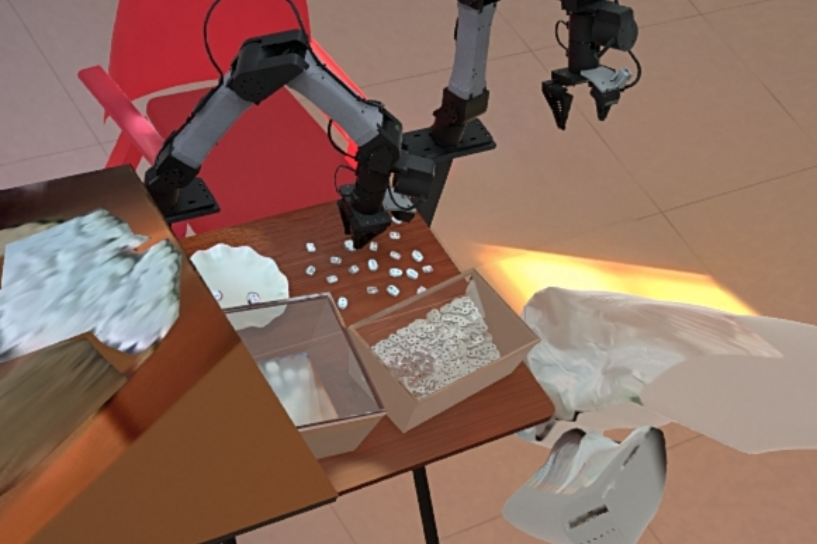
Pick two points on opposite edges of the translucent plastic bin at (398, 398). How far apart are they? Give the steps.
Actual span ≈ 20.0 cm
Opposite edges: (423, 291), (471, 394)
Span in the image = √((471 − 423)² + (394 − 291)²) = 114 px
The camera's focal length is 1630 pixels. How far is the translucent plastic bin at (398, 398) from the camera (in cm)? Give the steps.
Distance = focal length × actual span ÷ span in the image = 1630 × 20.0 ÷ 114 = 286.0 cm
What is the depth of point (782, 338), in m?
3.524
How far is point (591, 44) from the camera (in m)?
2.880
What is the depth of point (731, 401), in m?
3.223
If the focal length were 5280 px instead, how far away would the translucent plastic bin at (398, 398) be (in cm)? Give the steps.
Distance = focal length × actual span ÷ span in the image = 5280 × 20.0 ÷ 114 = 926.3 cm
